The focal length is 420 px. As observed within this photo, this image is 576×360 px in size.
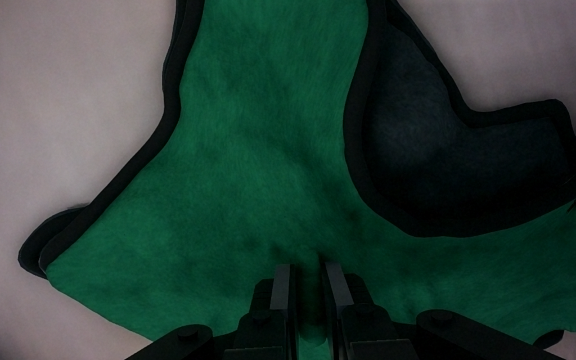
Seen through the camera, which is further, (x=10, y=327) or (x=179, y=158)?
(x=10, y=327)

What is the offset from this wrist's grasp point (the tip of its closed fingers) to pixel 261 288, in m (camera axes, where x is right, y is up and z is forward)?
(-0.016, 0.005, -0.007)

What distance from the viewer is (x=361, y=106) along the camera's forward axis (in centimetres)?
14.6

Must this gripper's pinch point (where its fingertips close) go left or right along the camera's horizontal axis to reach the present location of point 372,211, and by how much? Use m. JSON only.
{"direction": "right", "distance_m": 0.023}

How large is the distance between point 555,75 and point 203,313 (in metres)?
0.17

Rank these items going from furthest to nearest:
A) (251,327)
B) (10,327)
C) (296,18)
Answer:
(10,327)
(296,18)
(251,327)

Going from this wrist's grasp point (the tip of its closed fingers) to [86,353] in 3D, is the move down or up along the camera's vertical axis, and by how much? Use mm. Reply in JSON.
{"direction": "down", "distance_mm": 41}

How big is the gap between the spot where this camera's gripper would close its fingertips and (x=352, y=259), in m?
0.02

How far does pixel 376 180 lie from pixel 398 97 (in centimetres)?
3.5

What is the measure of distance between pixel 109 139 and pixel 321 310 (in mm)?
114

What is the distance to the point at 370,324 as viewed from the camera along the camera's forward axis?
104 mm

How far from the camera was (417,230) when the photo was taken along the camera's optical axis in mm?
156

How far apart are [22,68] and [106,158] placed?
0.05m

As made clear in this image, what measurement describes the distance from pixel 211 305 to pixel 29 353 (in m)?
0.10

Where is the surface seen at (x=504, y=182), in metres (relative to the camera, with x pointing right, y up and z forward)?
(0.085, -0.001, 0.167)

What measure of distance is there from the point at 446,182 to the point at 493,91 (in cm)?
4.2

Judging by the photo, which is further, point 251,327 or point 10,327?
point 10,327

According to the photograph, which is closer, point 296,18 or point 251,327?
point 251,327

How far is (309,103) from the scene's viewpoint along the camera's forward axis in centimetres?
15.3

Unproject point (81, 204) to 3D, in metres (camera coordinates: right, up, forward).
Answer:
(-0.091, -0.011, 0.186)

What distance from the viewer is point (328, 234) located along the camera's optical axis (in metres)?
0.15

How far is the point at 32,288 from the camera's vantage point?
0.20m

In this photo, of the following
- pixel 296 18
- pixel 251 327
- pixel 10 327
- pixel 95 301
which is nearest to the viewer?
pixel 251 327

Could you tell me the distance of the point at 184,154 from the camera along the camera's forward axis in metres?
0.16

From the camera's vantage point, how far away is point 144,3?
0.17m

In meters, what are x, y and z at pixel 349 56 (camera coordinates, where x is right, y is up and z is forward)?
(0.021, 0.041, 0.142)

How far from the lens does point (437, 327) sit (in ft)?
0.33
